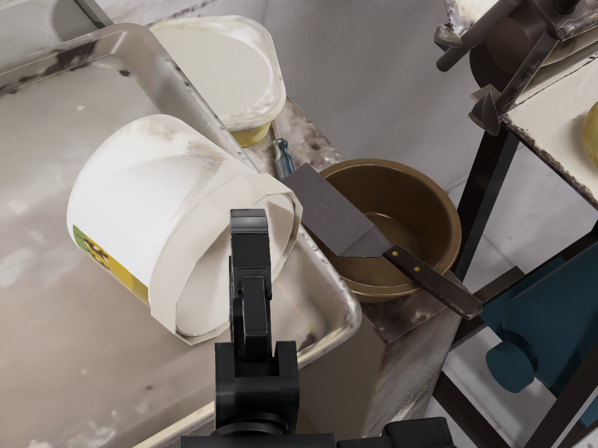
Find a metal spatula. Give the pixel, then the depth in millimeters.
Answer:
(355, 227), 1029 millimeters

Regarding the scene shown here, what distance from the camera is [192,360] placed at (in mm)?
821

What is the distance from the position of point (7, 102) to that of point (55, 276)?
0.231 metres

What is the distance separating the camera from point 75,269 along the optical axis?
0.869 m

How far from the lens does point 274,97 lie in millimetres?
1124

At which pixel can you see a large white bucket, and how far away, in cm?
[180,243], 72.3 cm

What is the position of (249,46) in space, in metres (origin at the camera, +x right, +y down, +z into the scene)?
(-0.063, -0.224, 1.172)

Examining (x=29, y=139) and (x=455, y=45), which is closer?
(x=29, y=139)

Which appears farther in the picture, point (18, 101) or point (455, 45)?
point (455, 45)

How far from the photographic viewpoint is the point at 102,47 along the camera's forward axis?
103.1 cm

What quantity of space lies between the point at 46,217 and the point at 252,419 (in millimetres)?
397

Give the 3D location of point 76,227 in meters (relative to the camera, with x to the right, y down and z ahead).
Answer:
(-0.188, 0.003, 0.789)

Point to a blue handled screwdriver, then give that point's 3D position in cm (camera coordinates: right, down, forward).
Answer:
(284, 166), at (-1.7, -6.9, 112.1)

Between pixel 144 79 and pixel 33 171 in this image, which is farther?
pixel 144 79

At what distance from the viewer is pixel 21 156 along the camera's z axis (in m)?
0.945

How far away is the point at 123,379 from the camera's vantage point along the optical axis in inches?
31.72

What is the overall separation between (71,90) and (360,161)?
1.085 ft

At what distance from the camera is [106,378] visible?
0.805 meters

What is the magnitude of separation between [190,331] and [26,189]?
247mm

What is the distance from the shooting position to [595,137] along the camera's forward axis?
3.680 feet
